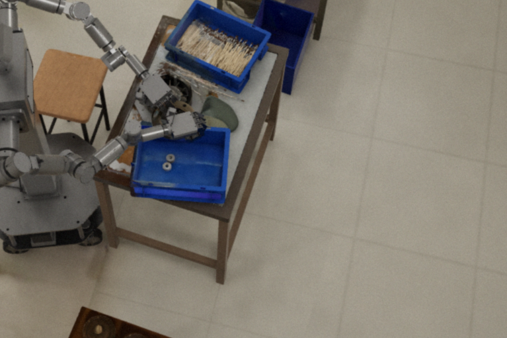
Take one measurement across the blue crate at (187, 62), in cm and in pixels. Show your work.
True size ≈ 40.7 cm
Edges: (176, 25), (255, 63)
Size in the image = √((255 − 176)² + (63 − 25)²) = 88 px
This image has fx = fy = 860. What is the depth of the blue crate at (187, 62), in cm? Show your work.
Depth = focal length × true size / size in the image = 860 × 40.7 / 88 = 397.8 cm
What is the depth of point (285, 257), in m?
4.294
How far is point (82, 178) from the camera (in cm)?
326.3
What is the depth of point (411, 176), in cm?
451.0
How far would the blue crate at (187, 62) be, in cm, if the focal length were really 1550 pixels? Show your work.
Depth = focal length × true size / size in the image = 1550 × 40.7 / 88 = 716.9 cm
